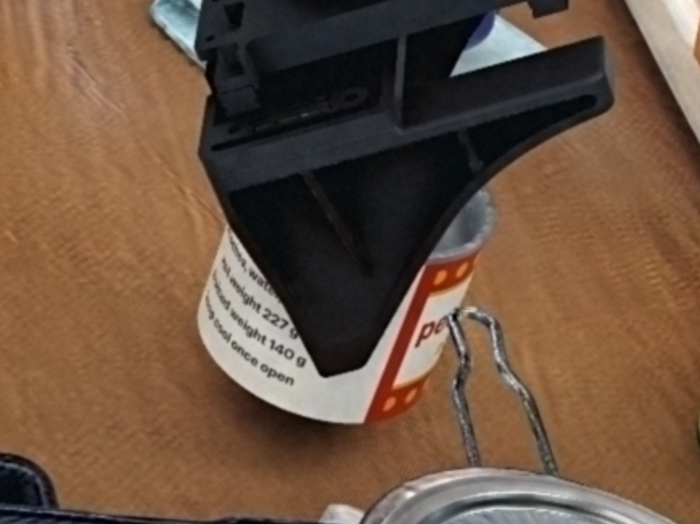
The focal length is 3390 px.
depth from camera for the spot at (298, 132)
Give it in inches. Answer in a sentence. It's 31.9 inches away.
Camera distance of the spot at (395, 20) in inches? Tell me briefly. Roughly 32.1 inches.
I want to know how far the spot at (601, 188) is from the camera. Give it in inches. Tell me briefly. Estimated at 42.3 inches.
